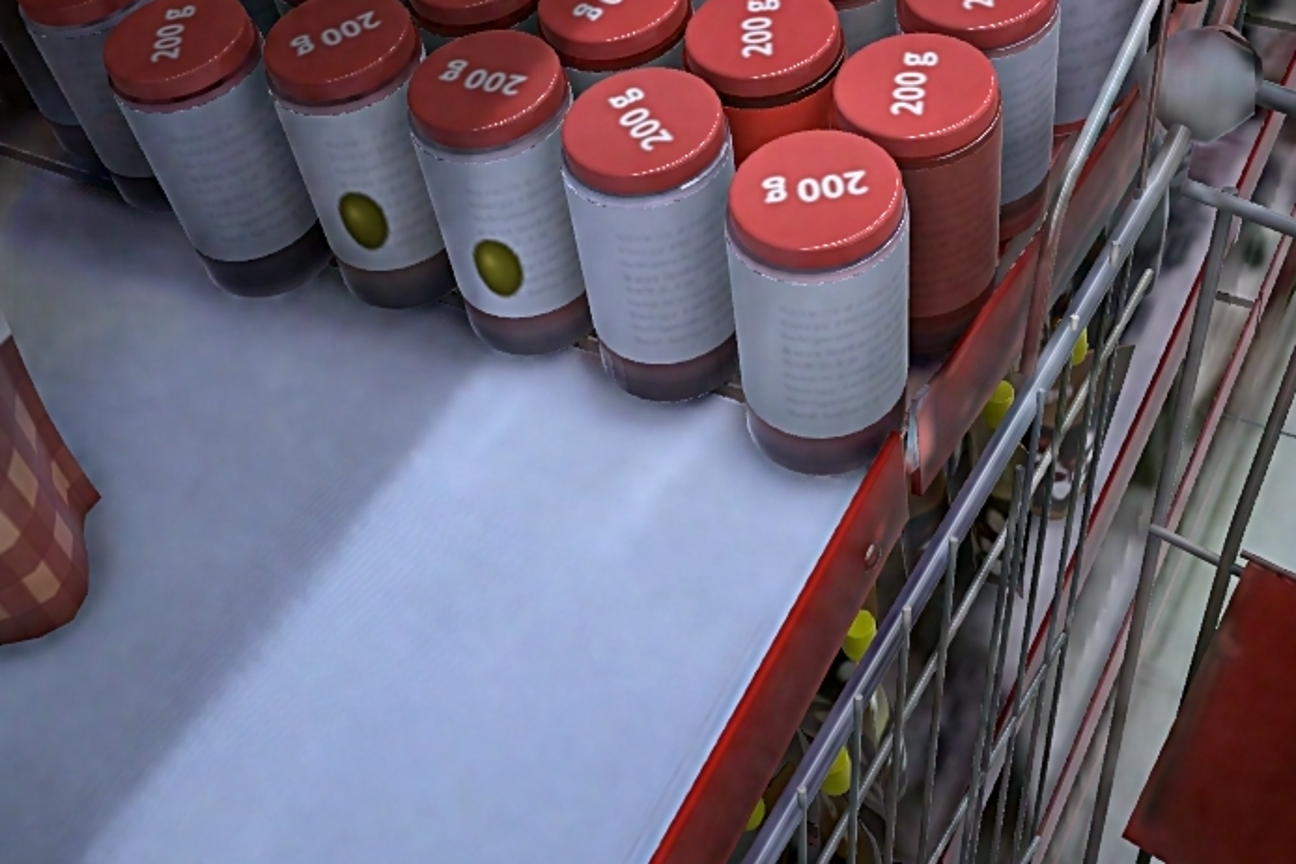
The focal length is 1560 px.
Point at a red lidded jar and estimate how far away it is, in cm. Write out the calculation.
Pixel: (830, 342)
Opposite edges: (737, 341), (907, 329)
Size in the image = √((907 - 737)² + (341 - 329)²) = 170 px
Actual size ≈ 5.4 cm
Depth = focal length × actual size / size in the image = 1560 × 5.4 / 170 = 49.6 cm
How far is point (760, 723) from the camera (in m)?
0.462
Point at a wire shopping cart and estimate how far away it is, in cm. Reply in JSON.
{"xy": [1278, 702], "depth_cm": 61.1}
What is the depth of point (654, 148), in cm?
48.0
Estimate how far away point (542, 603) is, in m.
0.503
